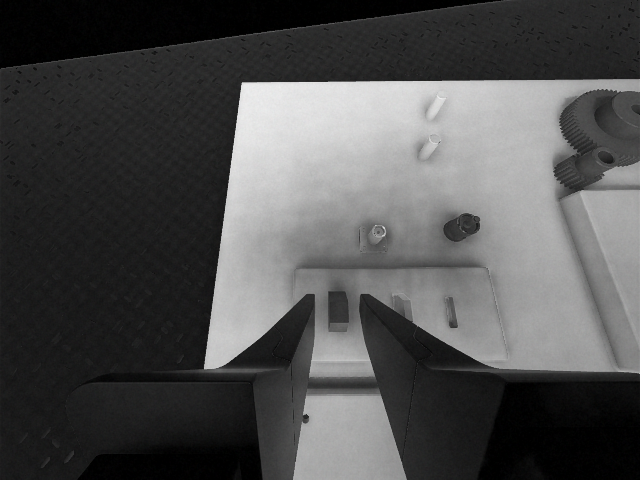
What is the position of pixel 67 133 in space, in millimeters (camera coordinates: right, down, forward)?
(-206, -87, 175)

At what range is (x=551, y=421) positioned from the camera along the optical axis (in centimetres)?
3.3

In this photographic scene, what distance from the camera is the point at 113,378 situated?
32mm

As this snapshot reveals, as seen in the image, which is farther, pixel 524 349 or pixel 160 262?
pixel 160 262

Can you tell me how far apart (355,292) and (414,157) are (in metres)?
0.111

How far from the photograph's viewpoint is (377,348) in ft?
0.260

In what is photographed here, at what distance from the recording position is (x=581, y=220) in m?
0.135

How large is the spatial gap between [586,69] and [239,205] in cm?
32.7

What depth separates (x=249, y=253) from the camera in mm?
140

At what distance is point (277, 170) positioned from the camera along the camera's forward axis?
158mm

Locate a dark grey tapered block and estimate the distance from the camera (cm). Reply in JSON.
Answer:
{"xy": [338, 312], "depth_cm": 10.6}

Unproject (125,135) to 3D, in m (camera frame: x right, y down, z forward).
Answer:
(-0.159, -0.085, 0.176)

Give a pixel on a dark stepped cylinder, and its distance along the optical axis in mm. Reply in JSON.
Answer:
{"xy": [460, 229], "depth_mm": 128}

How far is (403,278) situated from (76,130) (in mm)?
277

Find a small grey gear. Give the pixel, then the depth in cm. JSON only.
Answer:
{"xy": [592, 161], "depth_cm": 13.6}

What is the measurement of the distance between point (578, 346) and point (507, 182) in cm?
10.8

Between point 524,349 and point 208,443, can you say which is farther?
point 524,349

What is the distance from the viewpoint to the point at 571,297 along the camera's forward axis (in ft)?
0.430

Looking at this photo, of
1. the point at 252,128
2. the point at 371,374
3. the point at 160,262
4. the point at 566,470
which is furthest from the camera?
the point at 252,128

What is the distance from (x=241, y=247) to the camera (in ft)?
0.463
